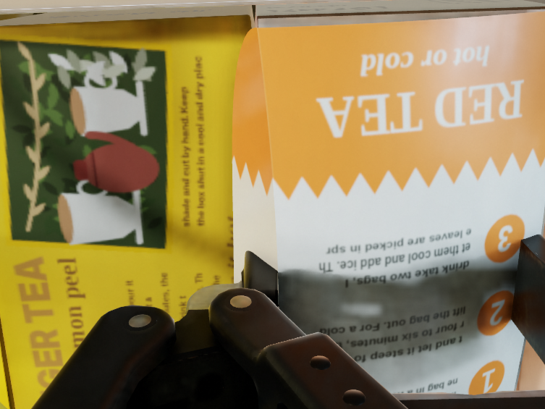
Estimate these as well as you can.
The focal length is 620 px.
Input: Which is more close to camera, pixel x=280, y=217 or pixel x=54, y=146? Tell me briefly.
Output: That's pixel x=280, y=217.
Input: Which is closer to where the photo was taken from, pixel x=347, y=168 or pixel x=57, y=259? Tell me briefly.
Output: That would be pixel x=347, y=168.
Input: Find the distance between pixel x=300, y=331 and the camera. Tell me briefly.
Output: About 4.2 in.
